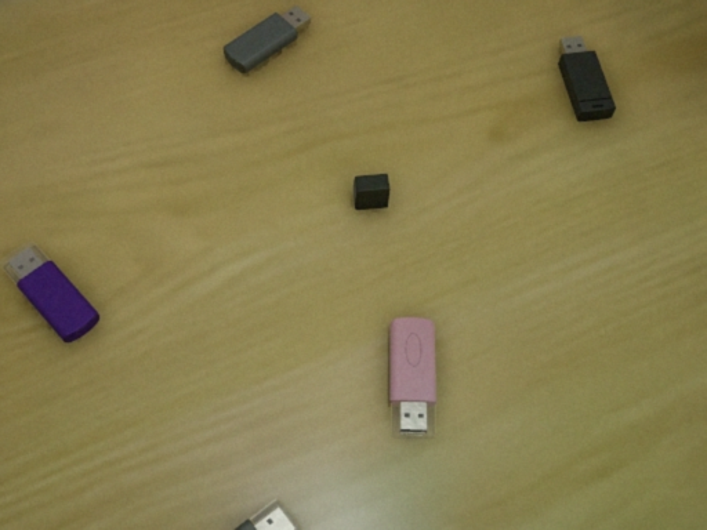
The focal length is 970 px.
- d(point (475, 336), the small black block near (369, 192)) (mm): 84
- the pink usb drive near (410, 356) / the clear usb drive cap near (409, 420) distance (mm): 30
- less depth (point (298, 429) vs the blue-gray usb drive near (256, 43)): point (298, 429)
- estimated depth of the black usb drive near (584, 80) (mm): 508
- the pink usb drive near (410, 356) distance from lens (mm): 431
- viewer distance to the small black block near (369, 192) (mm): 461
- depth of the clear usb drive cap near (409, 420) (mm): 417
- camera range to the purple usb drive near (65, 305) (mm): 436
